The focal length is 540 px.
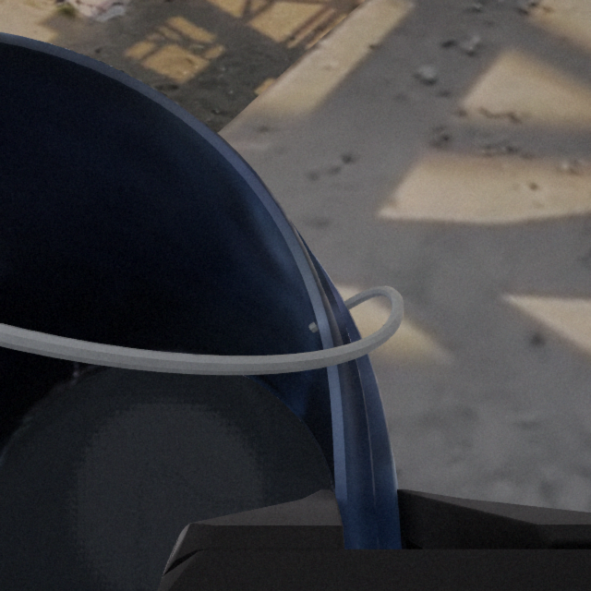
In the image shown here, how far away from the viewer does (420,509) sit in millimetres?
108

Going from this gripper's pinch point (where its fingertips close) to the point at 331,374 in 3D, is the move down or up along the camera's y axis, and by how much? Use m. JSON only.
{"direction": "up", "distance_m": 0.038}

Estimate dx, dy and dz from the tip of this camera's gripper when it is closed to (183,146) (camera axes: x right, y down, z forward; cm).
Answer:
(-4.6, -9.4, 0.9)

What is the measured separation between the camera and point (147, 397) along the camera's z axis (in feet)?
1.087

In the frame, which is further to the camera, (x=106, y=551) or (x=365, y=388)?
(x=106, y=551)

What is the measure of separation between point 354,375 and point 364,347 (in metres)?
0.035

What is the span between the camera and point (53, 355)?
6.3cm

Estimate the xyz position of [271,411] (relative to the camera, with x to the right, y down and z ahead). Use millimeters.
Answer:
(-15, 71, 334)

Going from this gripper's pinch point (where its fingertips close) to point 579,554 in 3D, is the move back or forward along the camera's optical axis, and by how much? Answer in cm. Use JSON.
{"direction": "back", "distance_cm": 7.8}

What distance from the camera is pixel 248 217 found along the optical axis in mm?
144

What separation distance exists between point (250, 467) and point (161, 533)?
0.198 ft

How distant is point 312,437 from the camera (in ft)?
1.090

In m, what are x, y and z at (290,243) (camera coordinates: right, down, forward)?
(-0.001, -0.012, 0.124)

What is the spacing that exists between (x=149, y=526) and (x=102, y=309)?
126 mm

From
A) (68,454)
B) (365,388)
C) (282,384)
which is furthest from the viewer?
(68,454)

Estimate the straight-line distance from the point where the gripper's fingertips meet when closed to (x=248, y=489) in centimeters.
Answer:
19.5

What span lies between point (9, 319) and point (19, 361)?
36 mm

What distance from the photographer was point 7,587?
28.6cm

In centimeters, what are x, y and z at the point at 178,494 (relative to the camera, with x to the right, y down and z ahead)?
(-6.7, 11.4, 31.1)

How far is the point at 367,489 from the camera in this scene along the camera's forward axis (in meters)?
0.113

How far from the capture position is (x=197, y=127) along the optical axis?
13.4 centimetres

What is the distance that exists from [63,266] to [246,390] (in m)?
0.141

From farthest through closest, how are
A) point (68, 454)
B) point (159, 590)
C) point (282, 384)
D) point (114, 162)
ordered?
point (68, 454) → point (282, 384) → point (114, 162) → point (159, 590)

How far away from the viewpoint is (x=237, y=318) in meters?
0.242

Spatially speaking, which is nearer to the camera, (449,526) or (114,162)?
(449,526)

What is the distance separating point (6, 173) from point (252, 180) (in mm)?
108
